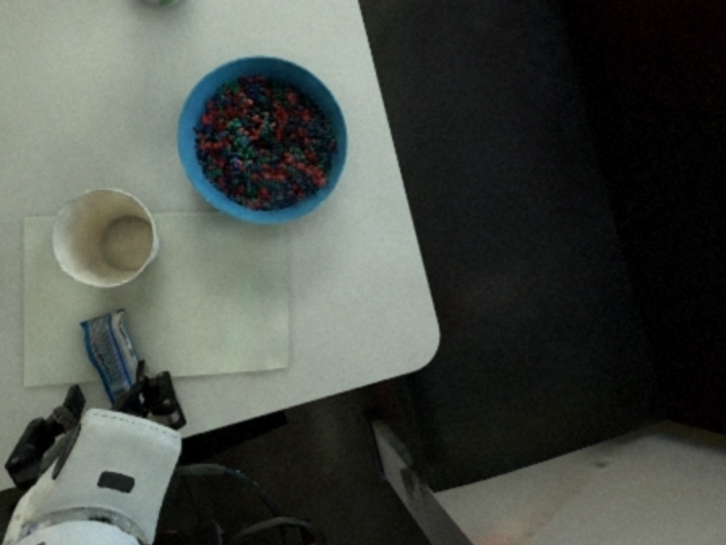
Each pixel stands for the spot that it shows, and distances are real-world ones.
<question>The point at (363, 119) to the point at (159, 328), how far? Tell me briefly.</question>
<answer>Around 33.9 cm, point to point.</answer>
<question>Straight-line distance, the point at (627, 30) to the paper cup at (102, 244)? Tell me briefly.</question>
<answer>Straight line: 86.7 cm.</answer>
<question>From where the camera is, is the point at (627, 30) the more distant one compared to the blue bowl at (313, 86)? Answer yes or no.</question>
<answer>yes</answer>
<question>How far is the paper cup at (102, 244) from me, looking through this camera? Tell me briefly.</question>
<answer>The paper cup at (102, 244) sits about 50.1 cm away.</answer>
